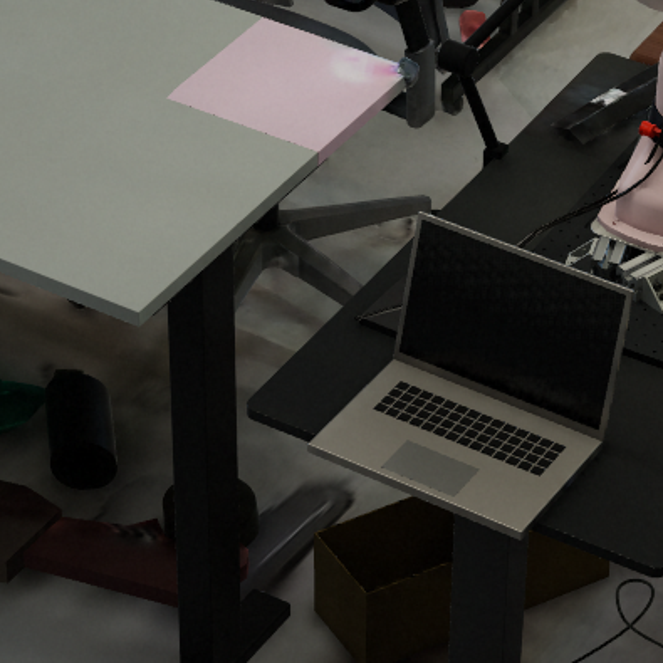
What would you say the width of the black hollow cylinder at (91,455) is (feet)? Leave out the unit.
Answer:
0.4
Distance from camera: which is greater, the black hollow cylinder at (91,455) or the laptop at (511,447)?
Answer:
black hollow cylinder
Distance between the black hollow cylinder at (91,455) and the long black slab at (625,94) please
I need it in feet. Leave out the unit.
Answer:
3.8
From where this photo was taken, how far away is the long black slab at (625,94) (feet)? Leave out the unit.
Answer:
15.4
